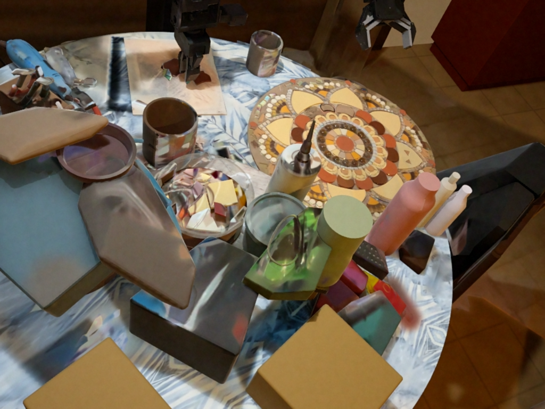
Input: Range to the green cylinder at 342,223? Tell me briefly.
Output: Close to 89.5 centimetres.
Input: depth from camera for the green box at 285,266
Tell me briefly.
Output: 86.8 centimetres.
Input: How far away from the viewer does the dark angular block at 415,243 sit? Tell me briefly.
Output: Roughly 118.8 centimetres from the viewpoint.
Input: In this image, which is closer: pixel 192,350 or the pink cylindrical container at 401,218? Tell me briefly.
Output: Pixel 192,350 is the nearer one.
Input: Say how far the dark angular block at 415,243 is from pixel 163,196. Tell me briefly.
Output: It's about 59.5 centimetres.
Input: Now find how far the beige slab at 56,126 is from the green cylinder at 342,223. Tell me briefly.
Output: Around 47.5 centimetres, point to point.
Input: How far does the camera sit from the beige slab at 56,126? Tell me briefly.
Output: Around 80.5 centimetres.
